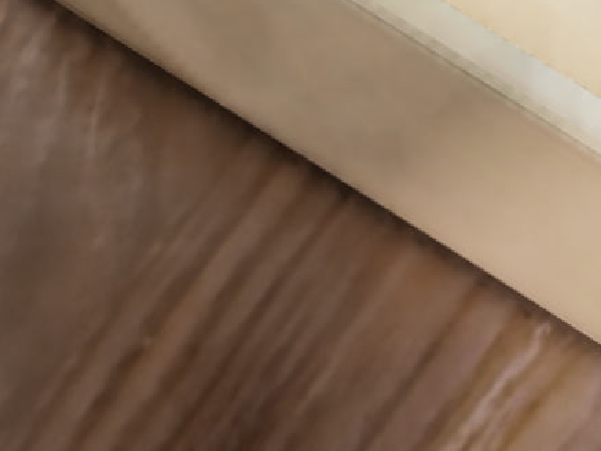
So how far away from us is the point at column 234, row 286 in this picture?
143 millimetres

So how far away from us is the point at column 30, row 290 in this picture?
137 millimetres

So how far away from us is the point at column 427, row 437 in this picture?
145 millimetres

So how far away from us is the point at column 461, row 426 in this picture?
146 millimetres

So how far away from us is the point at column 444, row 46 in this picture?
88 millimetres

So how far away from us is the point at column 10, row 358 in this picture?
134 millimetres

